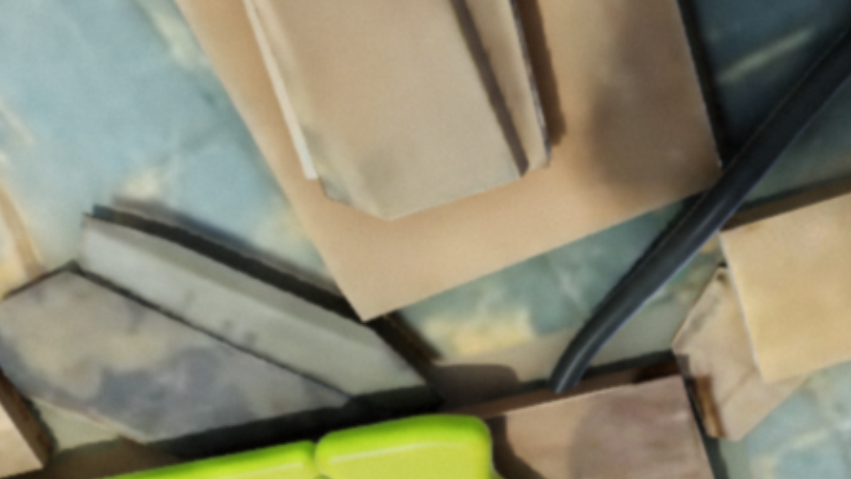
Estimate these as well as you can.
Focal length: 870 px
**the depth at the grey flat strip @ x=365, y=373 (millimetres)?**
229 mm

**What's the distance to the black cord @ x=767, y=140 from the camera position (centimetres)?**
18.3 cm

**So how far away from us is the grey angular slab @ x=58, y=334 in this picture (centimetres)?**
22.5 cm

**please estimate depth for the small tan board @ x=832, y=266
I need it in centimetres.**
20.4 cm

